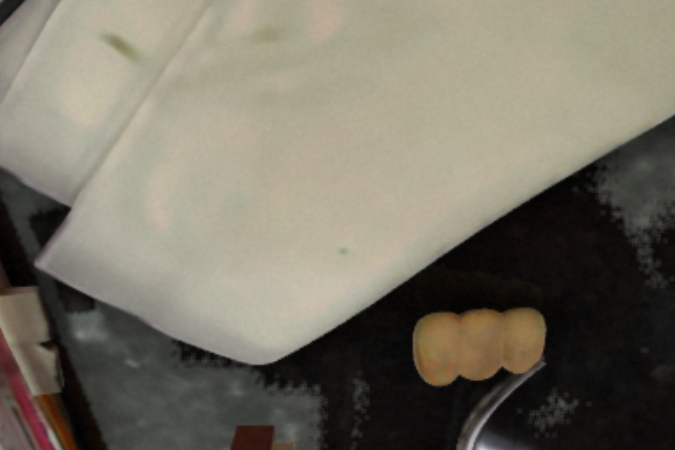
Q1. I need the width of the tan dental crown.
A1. 11 mm

